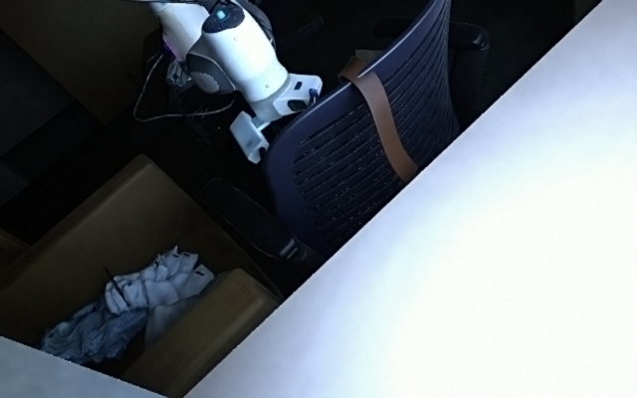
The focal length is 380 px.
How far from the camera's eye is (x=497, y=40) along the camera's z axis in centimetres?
184.0

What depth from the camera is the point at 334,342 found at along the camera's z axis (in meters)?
0.366

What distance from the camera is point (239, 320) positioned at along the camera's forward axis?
556mm

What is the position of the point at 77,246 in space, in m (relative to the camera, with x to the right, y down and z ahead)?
(-0.642, 0.126, 1.018)

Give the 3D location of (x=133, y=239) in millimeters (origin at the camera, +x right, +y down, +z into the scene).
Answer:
(-533, 116, 1105)

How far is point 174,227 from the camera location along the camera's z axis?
116.6cm

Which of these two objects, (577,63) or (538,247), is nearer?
(538,247)

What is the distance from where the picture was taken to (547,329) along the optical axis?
0.293 metres

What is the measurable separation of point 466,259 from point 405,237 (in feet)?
0.222

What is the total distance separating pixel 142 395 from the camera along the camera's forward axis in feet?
1.183

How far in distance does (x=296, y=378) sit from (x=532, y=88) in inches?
16.70

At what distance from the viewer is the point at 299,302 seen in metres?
0.414

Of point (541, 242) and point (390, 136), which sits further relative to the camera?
point (390, 136)

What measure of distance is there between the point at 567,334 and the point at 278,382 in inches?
9.83

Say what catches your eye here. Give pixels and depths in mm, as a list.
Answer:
- black office chair (263, 230): 616 mm

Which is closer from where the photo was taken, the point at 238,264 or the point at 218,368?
the point at 218,368

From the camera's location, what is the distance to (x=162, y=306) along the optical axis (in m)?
0.818

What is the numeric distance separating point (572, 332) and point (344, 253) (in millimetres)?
219
